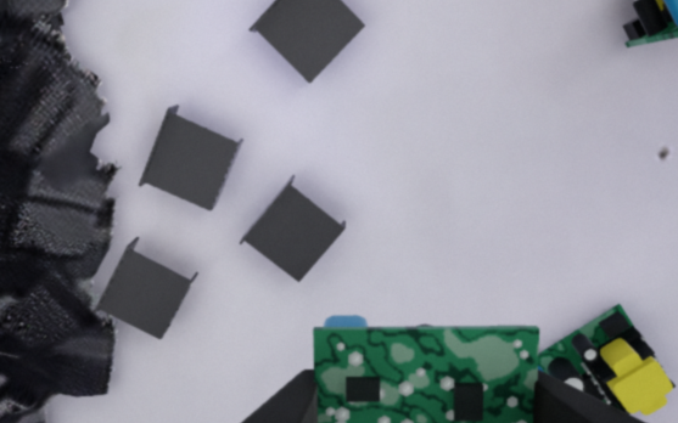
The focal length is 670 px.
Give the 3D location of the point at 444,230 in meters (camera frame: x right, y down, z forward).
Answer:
(0.031, 0.006, 0.199)

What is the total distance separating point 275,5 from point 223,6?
0.02m

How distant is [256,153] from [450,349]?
11.5 cm

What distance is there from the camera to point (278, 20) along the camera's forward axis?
6.92 inches

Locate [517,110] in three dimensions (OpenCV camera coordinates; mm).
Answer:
(51, -29, 190)

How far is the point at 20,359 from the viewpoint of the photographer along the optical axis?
0.639ft

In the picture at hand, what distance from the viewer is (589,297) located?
0.20m

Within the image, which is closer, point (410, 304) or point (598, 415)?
point (598, 415)

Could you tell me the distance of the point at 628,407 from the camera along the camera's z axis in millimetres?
187

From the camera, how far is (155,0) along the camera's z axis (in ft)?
0.61

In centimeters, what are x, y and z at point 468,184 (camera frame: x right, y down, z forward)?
(3.8, -0.8, 19.6)

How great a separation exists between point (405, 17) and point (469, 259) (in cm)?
7.2

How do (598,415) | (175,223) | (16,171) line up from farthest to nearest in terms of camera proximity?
(175,223) > (16,171) > (598,415)

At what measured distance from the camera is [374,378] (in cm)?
9.4

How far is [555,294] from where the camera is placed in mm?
202

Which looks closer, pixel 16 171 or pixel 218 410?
pixel 16 171

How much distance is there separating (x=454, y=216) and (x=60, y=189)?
0.365 feet

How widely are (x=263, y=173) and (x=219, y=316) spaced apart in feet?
0.15

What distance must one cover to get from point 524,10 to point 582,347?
9.7cm

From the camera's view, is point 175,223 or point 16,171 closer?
point 16,171

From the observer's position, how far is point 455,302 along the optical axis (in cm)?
20.4

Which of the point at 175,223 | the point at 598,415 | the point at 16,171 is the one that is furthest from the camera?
the point at 175,223

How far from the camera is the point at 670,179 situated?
0.19 meters
